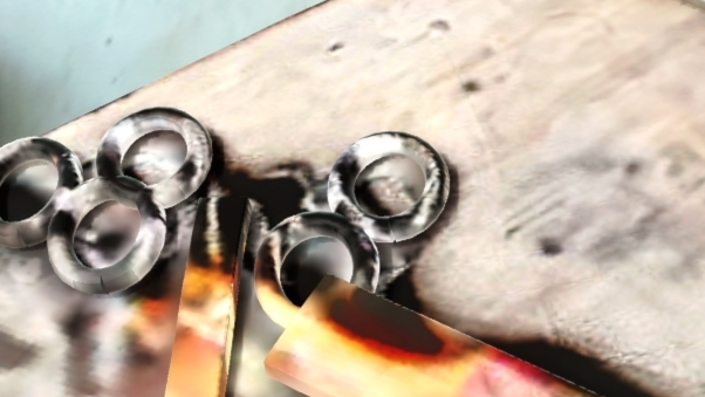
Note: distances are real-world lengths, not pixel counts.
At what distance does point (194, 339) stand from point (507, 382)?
0.11 m

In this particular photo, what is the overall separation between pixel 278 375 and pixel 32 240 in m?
0.12

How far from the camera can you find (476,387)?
1.447 feet

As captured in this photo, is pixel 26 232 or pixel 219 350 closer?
pixel 219 350

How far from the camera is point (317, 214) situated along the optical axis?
0.51 m

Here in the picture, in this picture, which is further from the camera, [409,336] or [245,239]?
[245,239]

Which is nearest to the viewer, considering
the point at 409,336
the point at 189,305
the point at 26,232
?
the point at 409,336

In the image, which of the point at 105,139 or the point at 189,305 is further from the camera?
the point at 105,139

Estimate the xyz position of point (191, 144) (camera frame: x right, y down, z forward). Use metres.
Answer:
(-0.061, -0.020, 0.541)

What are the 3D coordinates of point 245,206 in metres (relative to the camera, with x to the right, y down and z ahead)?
(-0.039, 0.003, 0.518)

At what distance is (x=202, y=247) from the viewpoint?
50.7cm

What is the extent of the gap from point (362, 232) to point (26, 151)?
14.4cm

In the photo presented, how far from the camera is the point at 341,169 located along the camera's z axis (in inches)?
20.52

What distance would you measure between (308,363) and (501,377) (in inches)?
2.44

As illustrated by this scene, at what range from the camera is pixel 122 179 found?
0.53 m

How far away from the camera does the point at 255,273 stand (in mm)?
493

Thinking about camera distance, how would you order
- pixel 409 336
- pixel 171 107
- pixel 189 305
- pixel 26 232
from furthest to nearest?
1. pixel 171 107
2. pixel 26 232
3. pixel 189 305
4. pixel 409 336

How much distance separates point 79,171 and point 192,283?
0.254 ft

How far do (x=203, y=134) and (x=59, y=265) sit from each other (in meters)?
0.08

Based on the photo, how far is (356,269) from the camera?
486 mm

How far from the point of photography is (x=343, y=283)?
46.9cm

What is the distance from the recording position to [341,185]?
1.691ft

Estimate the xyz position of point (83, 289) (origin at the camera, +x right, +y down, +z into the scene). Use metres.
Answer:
(-0.095, 0.033, 0.506)
